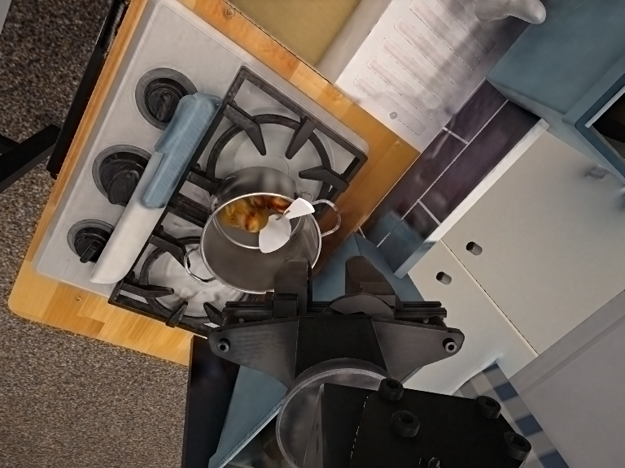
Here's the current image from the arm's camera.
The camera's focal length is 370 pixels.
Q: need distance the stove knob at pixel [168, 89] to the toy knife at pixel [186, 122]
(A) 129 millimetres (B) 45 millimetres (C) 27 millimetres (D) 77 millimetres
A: (C)
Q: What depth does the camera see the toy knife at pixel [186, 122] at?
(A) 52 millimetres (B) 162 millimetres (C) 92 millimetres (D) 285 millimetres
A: (D)
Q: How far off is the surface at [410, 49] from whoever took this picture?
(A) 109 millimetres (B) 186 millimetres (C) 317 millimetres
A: (C)
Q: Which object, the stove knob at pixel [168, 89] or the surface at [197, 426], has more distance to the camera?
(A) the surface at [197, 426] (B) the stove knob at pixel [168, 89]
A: (A)
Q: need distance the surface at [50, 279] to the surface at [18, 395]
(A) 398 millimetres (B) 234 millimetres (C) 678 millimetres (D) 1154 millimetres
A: (D)
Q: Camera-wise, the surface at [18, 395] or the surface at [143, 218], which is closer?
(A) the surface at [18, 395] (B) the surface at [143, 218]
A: (B)
